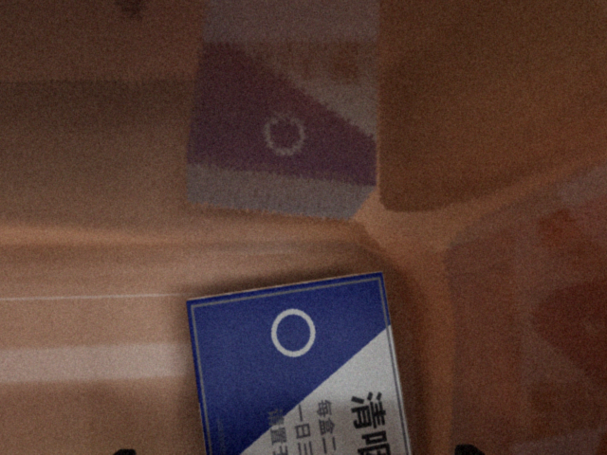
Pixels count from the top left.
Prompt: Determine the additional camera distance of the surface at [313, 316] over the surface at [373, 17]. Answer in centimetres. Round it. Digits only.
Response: 8

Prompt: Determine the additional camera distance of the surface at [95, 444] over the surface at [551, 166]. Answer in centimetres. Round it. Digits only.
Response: 6

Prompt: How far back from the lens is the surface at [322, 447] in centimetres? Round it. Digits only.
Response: 13

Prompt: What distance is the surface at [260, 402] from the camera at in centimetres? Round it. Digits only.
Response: 12

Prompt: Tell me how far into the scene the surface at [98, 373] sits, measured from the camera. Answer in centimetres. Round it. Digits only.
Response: 14

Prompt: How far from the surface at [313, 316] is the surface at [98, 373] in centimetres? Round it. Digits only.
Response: 6

